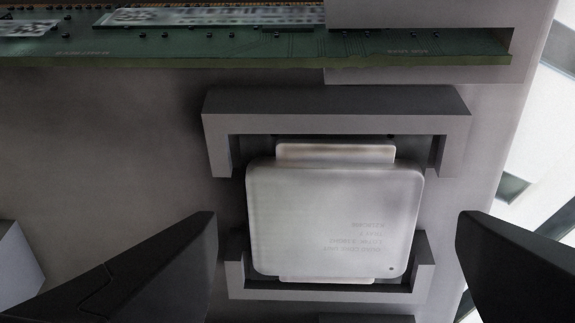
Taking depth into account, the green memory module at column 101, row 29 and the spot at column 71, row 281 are 4.7 cm apart.
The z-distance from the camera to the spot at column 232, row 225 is 13.8 cm.
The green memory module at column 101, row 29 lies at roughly 8.6 cm from the camera.
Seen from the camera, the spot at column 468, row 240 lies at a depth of 10.0 cm.
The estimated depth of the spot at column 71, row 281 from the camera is 6.7 cm.
